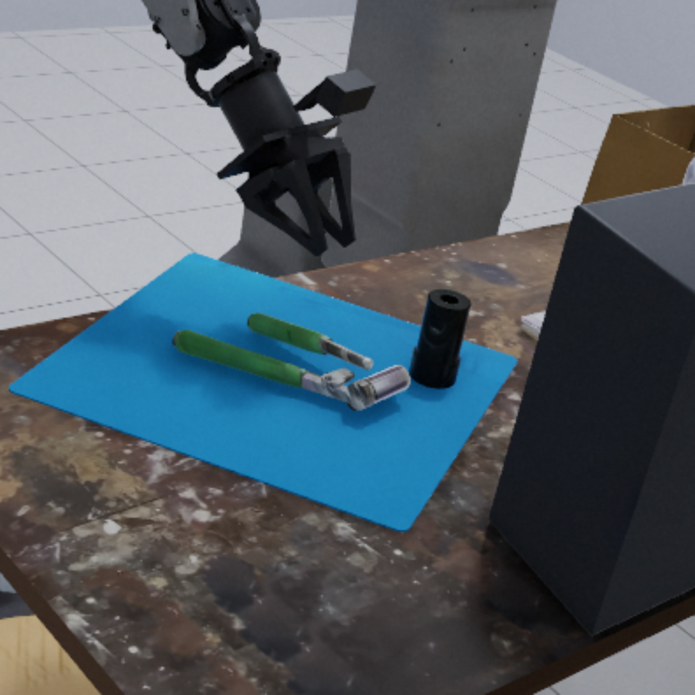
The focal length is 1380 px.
Quick one: the black cylindrical crimp holder @ (x=441, y=311) or the surface at (x=581, y=536), which is farther out from the camera? Answer: the black cylindrical crimp holder @ (x=441, y=311)
the green handled crimping pliers @ (x=200, y=348) or the dark grey box @ (x=667, y=343) nearer to camera Answer: the dark grey box
please estimate depth for the surface at (x=113, y=399)
Measure in inches. Answer: 44.8 inches
From the camera's point of view, is the surface at (x=281, y=95) or the surface at (x=453, y=100) farther away? Answer: the surface at (x=453, y=100)
I want to know how far the surface at (x=292, y=355) is from the camera. Measure in inches. Answer: 49.2 inches
At what distance from the camera does the surface at (x=58, y=395) appear, in inches? Answer: 44.4 inches
